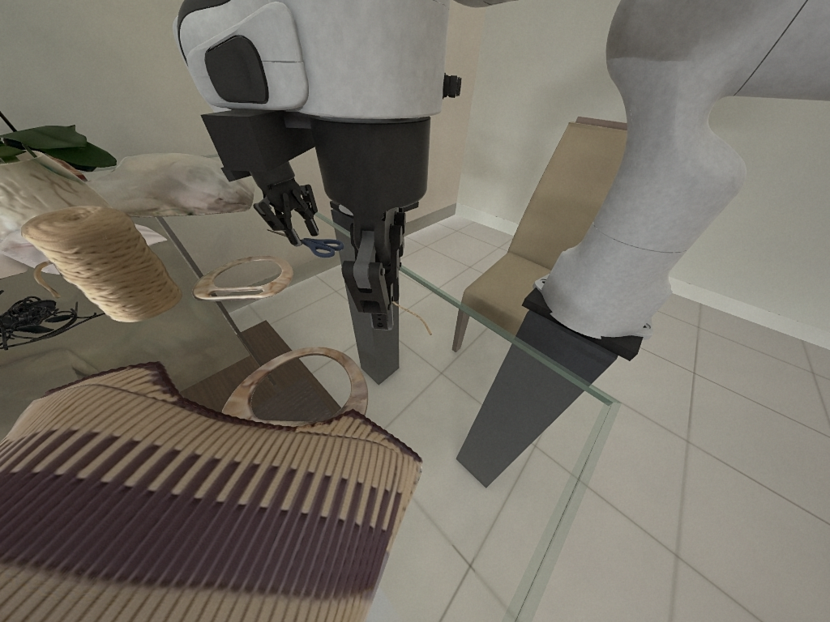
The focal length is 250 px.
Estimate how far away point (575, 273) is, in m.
0.371
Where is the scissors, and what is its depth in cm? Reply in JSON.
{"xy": [320, 243], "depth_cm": 56.0}
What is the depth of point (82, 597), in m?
0.110
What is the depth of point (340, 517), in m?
0.159
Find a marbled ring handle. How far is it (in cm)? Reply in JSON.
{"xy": [198, 291], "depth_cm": 43.2}
